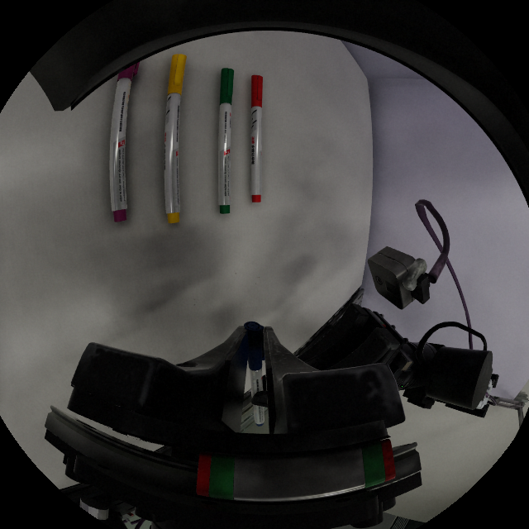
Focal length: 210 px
<question>If I wanted my jaws lined up with the white pen at pixel 173,130, how far would I slide sideways? In metres, please. Leave out the unit. Use signs: + is right.</question>
<answer>-0.058</answer>
<question>Along the approach direction, how far must the gripper still advance to reach the red pen cap at pixel 258,99? In metres, please. Leave out the unit.</question>
<answer>0.144</answer>
<question>Give the lateral move that would center the gripper on the yellow pen cap at pixel 175,74. In metres, please. Leave out the unit. Count right as positive.</question>
<answer>-0.058</answer>
<question>Tool tip moves 0.12 meters along its heading. Still short of the yellow pen cap at pixel 175,74 afterwards?</question>
<answer>no</answer>
<question>tcp to the white pen at pixel 173,130 along the approach axis, how far
In metres, please. Leave out the unit.</question>
<answer>0.068</answer>
